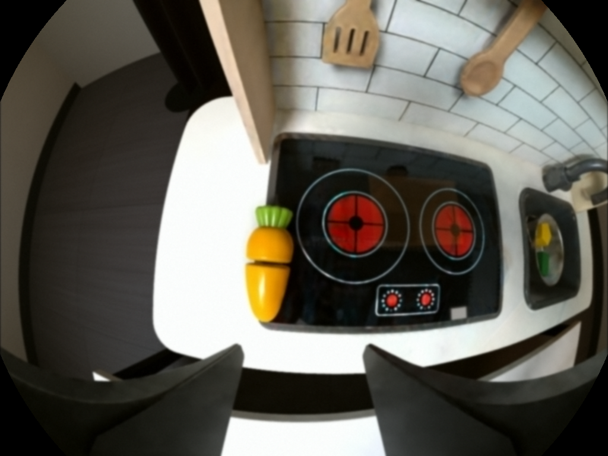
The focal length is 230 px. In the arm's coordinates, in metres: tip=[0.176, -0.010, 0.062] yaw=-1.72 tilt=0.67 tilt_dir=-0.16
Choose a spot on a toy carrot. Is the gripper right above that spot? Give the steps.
Toy carrot: at (277, 242)
Spot straight below the gripper: (302, 318)
Gap right in the image ≈ -0.018 m
Gap up in the image ≈ 0.062 m
Image right, in the arm's axes = (cos(yaw), sin(yaw)) = (cos(-1.72), sin(-1.72)) = (-0.149, -0.989)
Image up, in the arm's axes = (-sin(yaw), cos(yaw)) = (0.989, -0.149)
Move = gap right × image right + gap up × image up = -0.018 × (-0.149, -0.989) + 0.062 × (0.989, -0.149) = (0.064, 0.009) m
Goal = tip + move = (0.176, -0.010) + (0.064, 0.009) = (0.240, -0.001) m
Length of the move = √(0.064² + 0.009²) = 0.065 m
Lined up (within 0.02 m)? 0.065 ≥ 0.02, so no
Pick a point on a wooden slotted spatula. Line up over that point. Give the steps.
Wooden slotted spatula: at (361, 19)
Spot straight below the gripper: (302, 318)
Gap right in the image ≈ 0.037 m
Gap up in the image ≈ 0.192 m
Image right, in the arm's axes = (cos(yaw), sin(yaw)) = (cos(-1.72), sin(-1.72)) = (-0.149, -0.989)
Image up, in the arm's axes = (-sin(yaw), cos(yaw)) = (0.989, -0.149)
Move = gap right × image right + gap up × image up = 0.037 × (-0.149, -0.989) + 0.192 × (0.989, -0.149) = (0.184, -0.065) m
Goal = tip + move = (0.176, -0.010) + (0.184, -0.065) = (0.360, -0.075) m
Length of the move = √(0.184² + (-0.065)²) = 0.195 m
Lined up already (within 0.02 m)? 0.195 ≥ 0.02, so no
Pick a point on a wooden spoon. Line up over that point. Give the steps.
Wooden spoon: at (482, 70)
Spot straight below the gripper: (302, 318)
Gap right in the image ≈ 0.147 m
Gap up in the image ≈ 0.189 m
Image right, in the arm's axes = (cos(yaw), sin(yaw)) = (cos(-1.72), sin(-1.72)) = (-0.149, -0.989)
Image up, in the arm's axes = (-sin(yaw), cos(yaw)) = (0.989, -0.149)
Move = gap right × image right + gap up × image up = 0.147 × (-0.149, -0.989) + 0.189 × (0.989, -0.149) = (0.165, -0.174) m
Goal = tip + move = (0.176, -0.010) + (0.165, -0.174) = (0.341, -0.184) m
Length of the move = √(0.165² + (-0.174)²) = 0.240 m
Lined up already (within 0.02 m)? 0.240 ≥ 0.02, so no
